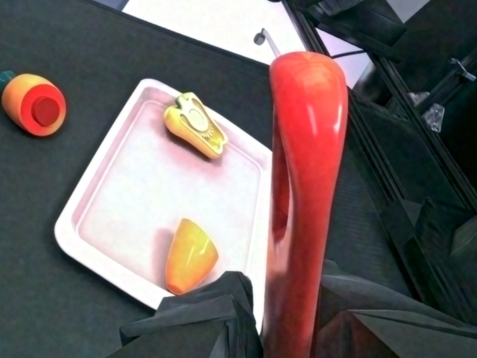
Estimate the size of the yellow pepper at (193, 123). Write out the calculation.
True size ~ 5.7 cm
Edges: (175, 105), (222, 152)
Apparent size = sqrt((222 - 175)**2 + (152 - 105)**2) = 66 px
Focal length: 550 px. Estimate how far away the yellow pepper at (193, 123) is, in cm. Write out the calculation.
Distance from the camera = focal length * true size / apparent size = 550 * 5.7 / 66 = 47.5 cm
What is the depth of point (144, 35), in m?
0.57
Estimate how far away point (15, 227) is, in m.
0.33
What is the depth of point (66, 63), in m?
0.46
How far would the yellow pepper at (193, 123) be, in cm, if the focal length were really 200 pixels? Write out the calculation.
Distance from the camera = focal length * true size / apparent size = 200 * 5.7 / 66 = 17.3 cm
